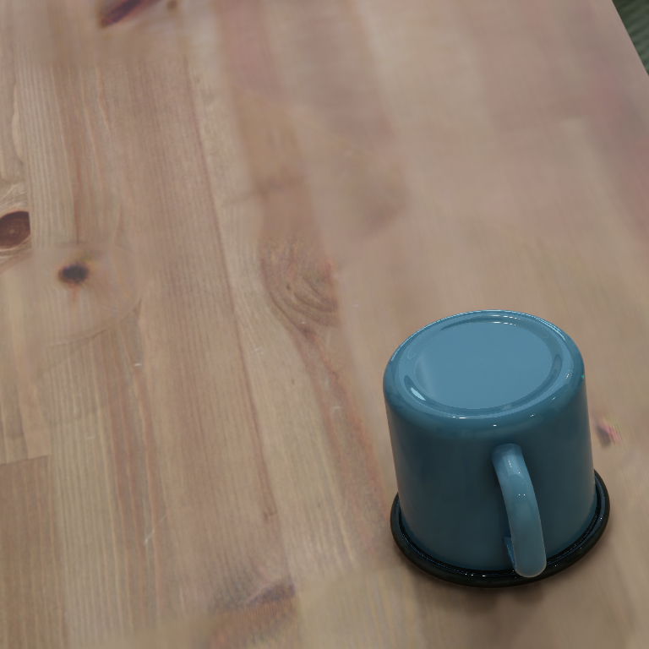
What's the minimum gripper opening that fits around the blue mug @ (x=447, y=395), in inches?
3.1 inches

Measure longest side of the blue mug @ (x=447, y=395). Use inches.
4.5 inches

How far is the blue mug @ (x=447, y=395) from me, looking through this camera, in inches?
40.6 inches

